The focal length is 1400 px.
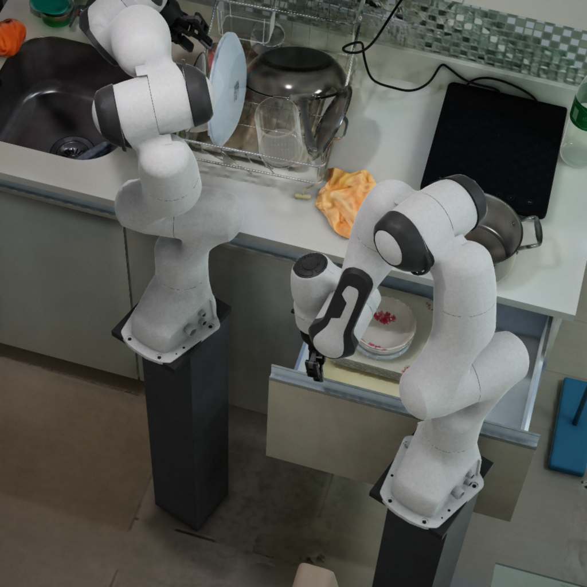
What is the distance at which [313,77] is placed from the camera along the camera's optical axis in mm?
3245

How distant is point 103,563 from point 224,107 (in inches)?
50.55

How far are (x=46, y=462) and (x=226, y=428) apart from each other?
2.022ft

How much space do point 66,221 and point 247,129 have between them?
49.0 centimetres

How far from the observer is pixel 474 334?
244.9cm

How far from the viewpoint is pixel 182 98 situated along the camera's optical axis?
246.7 centimetres

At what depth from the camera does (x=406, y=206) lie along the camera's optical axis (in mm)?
2386

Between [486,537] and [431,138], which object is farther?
[486,537]

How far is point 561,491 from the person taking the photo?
3839mm

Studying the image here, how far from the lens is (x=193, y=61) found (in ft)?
11.54

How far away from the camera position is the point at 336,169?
3.29 metres

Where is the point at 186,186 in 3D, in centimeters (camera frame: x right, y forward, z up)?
(-19.5, 256.3, 19.5)

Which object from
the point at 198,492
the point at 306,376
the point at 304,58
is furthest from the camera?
the point at 198,492

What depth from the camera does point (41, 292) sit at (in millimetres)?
3670

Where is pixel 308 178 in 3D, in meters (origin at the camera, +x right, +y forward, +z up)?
(0.036, 3.304, 0.270)

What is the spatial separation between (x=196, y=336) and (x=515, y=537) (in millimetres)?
1228

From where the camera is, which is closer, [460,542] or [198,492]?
[460,542]
